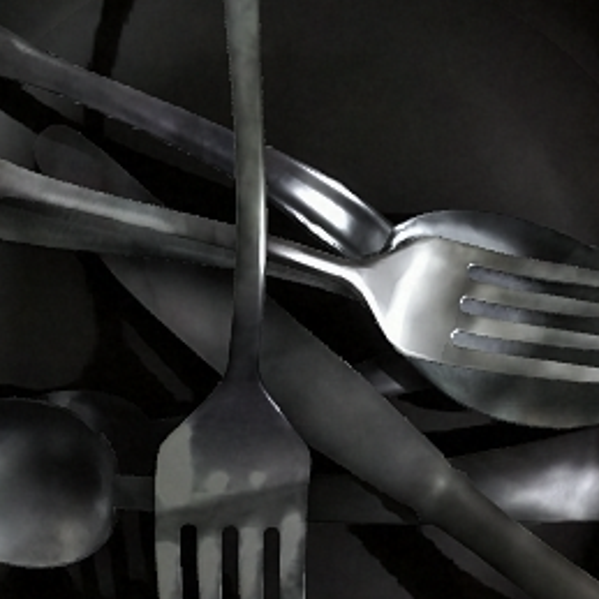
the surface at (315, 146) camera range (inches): 6
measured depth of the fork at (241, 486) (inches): 5
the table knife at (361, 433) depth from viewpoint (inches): 5
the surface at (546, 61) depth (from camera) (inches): 6
